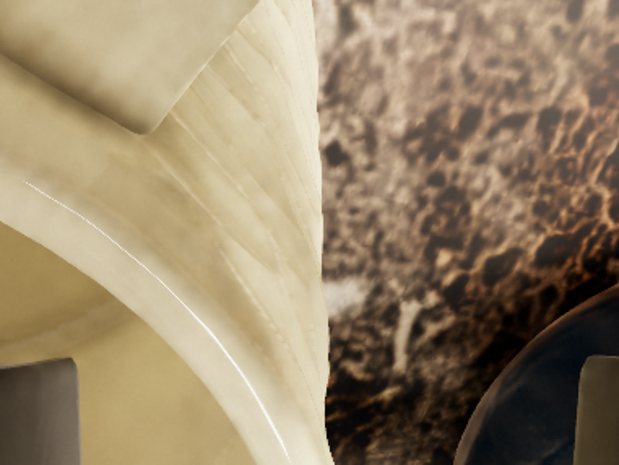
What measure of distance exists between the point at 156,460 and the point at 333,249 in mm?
50

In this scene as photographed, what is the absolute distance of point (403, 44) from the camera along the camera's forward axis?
16.0 cm

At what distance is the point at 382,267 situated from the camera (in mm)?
182

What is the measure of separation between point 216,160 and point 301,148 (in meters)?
0.023

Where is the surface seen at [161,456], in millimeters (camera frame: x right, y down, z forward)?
(-16, 25, 140)

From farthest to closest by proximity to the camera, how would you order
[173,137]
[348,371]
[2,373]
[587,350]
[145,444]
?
[348,371] → [587,350] → [145,444] → [173,137] → [2,373]

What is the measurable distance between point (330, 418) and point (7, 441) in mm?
142

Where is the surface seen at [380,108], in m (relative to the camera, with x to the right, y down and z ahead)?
(0.009, -0.016, 0.166)

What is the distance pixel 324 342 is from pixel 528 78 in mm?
76

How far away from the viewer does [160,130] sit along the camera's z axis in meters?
0.080

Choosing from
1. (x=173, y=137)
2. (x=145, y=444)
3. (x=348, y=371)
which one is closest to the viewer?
(x=173, y=137)

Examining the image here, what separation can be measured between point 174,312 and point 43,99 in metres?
0.015

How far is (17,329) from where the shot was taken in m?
0.171

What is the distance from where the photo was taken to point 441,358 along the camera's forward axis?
19.3cm

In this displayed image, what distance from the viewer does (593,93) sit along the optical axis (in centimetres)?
16.8

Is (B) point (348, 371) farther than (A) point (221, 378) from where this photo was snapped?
Yes

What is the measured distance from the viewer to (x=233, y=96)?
0.301 ft

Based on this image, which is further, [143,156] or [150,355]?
[150,355]

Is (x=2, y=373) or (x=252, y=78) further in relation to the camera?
(x=252, y=78)

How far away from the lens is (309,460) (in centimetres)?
8.0

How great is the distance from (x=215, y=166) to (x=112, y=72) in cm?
1.3

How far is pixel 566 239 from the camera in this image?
0.597 ft

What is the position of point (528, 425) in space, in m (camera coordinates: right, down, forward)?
(0.029, 0.026, 0.171)
